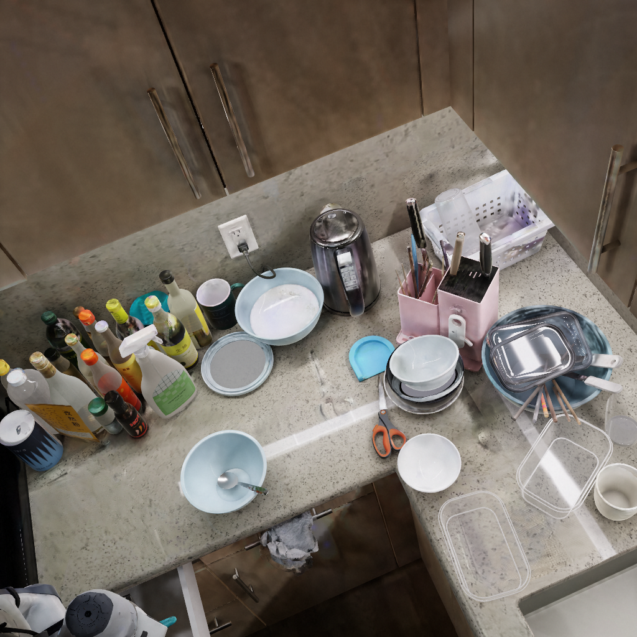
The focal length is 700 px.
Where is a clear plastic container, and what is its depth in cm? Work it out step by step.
Location: (466, 520)
Edge pixels: (466, 494), (502, 597)
Size in pixels = √((502 − 466)² + (597 − 494)²) = 109 px
Actual size ≈ 19.9 cm
Distance = focal length × actual size / size in pixels = 700 × 19.9 / 109 = 127.8 cm
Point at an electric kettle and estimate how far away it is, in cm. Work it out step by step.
Location: (355, 272)
Edge pixels: (330, 203), (356, 315)
Size in pixels = √((356 − 330)² + (315 − 203)²) = 115 px
Actual size ≈ 27.2 cm
Distance = focal length × actual size / size in pixels = 700 × 27.2 / 115 = 165.6 cm
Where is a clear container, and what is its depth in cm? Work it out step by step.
Location: (580, 448)
Edge pixels: (536, 508), (588, 422)
Size in pixels = √((588 − 536)² + (508 − 422)²) = 100 px
Actual size ≈ 19.8 cm
Distance = focal length × actual size / size in pixels = 700 × 19.8 / 100 = 138.6 cm
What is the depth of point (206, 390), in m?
1.67
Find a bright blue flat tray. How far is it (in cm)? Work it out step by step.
Location: (376, 351)
Edge pixels: (350, 365), (392, 345)
Size in pixels = √((392 − 350)² + (365 − 345)²) = 47 px
Actual size ≈ 11.1 cm
Distance = focal length × actual size / size in pixels = 700 × 11.1 / 47 = 165.3 cm
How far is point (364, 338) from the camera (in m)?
1.66
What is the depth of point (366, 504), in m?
1.66
